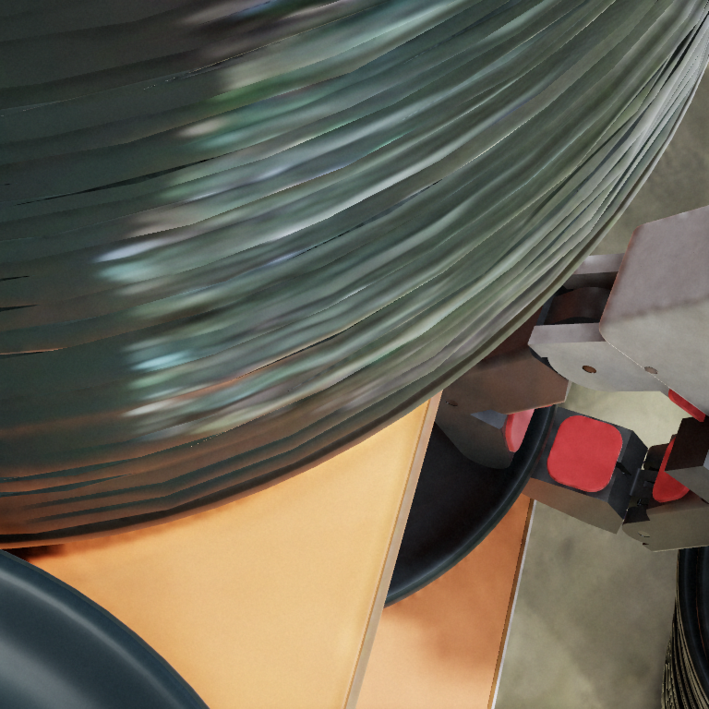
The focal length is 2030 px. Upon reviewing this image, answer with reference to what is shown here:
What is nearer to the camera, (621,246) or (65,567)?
(65,567)

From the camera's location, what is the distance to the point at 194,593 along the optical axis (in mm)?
490

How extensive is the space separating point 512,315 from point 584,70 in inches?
3.36

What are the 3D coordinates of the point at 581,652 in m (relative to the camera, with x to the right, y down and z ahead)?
(0.130, 0.171, 1.164)

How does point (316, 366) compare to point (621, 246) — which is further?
point (621, 246)

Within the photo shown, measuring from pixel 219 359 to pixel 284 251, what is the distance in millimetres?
36

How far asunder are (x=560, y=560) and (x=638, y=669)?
0.079 m

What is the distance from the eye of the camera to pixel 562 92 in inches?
16.69

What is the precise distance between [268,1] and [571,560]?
0.884 m

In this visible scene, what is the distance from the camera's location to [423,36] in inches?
14.45

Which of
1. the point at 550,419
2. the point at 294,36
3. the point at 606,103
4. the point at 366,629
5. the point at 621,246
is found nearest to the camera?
the point at 294,36

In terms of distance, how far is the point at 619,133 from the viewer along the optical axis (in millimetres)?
471

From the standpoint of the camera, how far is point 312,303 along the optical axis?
0.425 m

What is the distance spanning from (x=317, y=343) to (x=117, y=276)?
0.209ft

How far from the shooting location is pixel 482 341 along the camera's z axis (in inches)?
19.32

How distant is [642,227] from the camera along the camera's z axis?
2.522 feet

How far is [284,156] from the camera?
37.7cm

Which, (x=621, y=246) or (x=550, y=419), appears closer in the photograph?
(x=550, y=419)

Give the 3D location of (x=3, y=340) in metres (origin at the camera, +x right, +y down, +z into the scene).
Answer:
(-0.070, -0.003, 0.405)

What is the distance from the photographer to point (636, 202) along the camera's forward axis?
1292 mm

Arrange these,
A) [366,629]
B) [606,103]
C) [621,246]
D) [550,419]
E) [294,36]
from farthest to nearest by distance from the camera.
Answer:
[621,246] → [550,419] → [366,629] → [606,103] → [294,36]

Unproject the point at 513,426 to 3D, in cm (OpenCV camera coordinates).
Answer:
(7.0, 3.2, 89.7)
